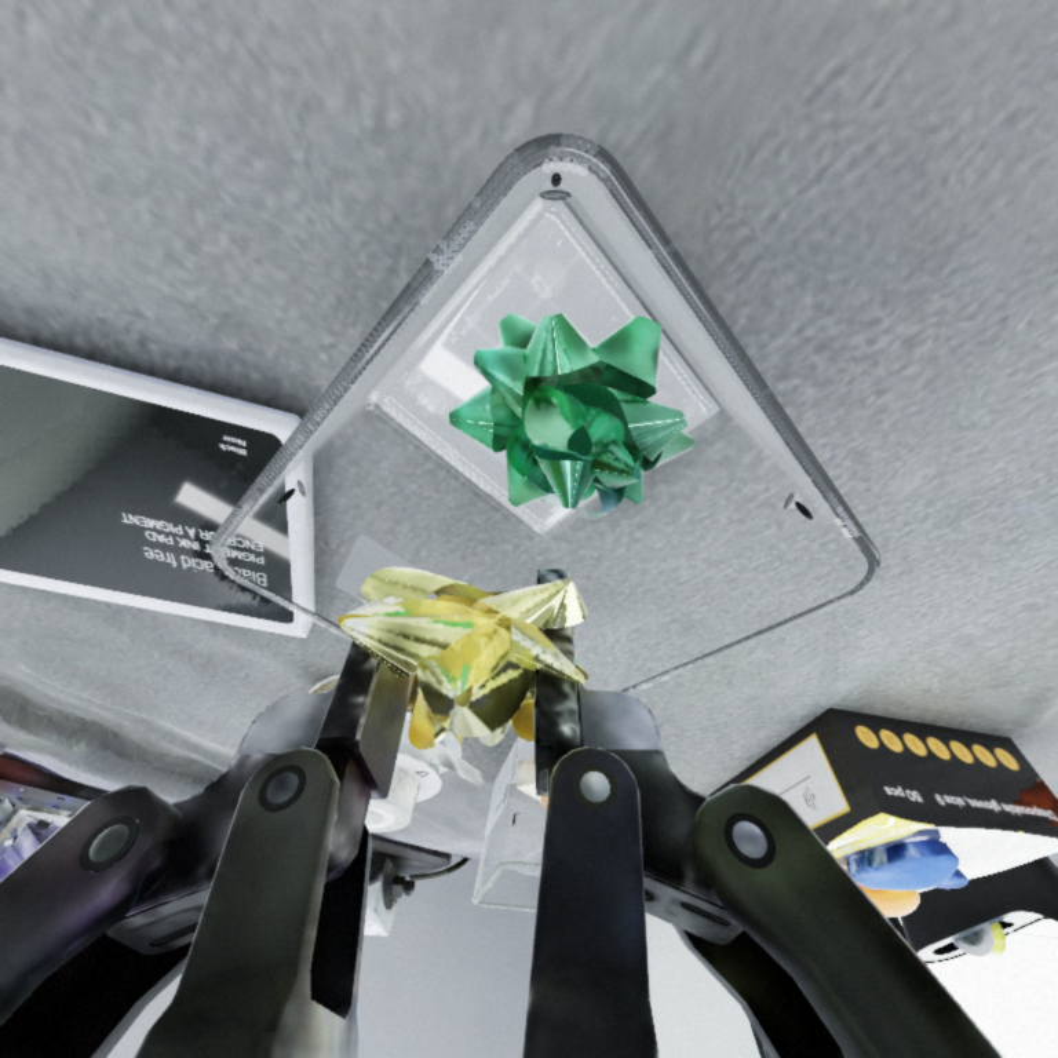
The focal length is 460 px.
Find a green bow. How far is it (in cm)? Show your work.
Location: (588, 440)
Edge pixels: (451, 409), (685, 421)
Size in pixels = √((685 - 451)² + (421 - 409)²) = 234 px
Real size ≈ 6.7 cm
Distance = focal length · real size / size in pixels = 460 · 6.7 / 234 = 13.2 cm
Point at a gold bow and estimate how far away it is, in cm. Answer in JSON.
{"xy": [459, 671], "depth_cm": 6.9}
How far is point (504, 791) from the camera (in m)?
0.281
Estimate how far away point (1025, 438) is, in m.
0.157
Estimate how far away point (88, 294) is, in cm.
13.6
